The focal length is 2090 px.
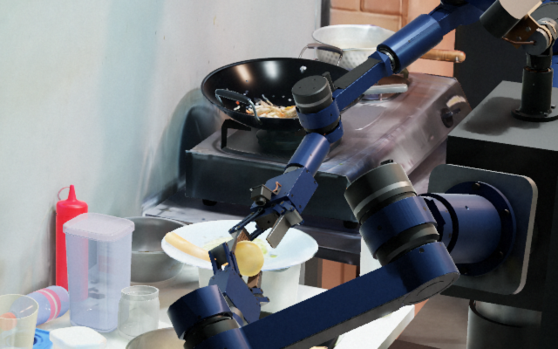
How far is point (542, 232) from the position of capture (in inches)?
115.23

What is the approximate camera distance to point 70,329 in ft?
11.275

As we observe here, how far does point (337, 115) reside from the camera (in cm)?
348.5

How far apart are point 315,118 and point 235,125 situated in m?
0.627

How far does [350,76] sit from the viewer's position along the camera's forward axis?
11.573 ft

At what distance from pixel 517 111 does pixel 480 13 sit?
2.137 ft

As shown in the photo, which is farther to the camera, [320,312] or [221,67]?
[221,67]

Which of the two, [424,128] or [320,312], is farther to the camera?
[424,128]

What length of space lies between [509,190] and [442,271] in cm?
24.8

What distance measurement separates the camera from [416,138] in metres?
4.290

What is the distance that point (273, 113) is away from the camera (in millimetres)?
4123

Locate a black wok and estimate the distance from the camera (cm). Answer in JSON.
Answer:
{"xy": [248, 78], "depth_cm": 423.1}

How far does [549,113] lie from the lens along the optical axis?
301.4 centimetres

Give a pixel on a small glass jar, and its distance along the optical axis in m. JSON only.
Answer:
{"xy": [132, 300], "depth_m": 3.548}

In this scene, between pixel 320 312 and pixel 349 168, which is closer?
pixel 320 312

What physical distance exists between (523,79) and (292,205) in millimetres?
499

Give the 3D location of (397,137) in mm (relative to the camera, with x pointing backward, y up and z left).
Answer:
(-4212, 75, -238)

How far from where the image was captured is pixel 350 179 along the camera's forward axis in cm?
396.9

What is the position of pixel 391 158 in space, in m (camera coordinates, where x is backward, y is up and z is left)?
(-4.159, 0.032, -0.224)
